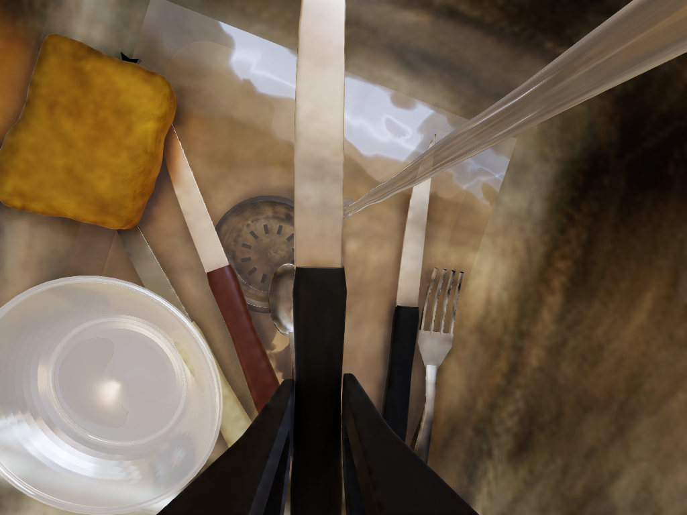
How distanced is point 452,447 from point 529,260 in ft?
0.413

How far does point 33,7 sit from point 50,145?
72 mm

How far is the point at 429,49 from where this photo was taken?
0.635ft

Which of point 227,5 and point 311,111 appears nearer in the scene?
point 311,111

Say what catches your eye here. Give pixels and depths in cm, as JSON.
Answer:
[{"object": "yellow sponge", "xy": [78, 114], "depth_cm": 15.4}, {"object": "translucent bowl", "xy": [143, 416], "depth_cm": 19.3}, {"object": "red handled knife", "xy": [217, 267], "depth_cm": 19.1}, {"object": "black handled knife", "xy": [319, 67], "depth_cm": 8.7}]

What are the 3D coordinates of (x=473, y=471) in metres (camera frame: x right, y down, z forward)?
(0.078, 0.128, 0.199)

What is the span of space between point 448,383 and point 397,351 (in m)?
0.044

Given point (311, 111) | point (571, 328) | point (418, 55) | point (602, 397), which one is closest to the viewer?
point (311, 111)

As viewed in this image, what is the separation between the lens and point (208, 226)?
0.623ft

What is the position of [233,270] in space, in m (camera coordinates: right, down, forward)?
(-0.064, 0.008, 0.191)

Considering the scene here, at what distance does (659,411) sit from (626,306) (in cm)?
4.4

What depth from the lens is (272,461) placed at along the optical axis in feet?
0.226

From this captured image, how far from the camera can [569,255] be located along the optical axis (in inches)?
7.35

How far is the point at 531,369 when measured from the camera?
0.187 meters

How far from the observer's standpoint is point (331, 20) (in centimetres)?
8.5

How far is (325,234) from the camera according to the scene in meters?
0.094

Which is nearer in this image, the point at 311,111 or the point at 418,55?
the point at 311,111

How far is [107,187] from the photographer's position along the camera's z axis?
0.160 metres
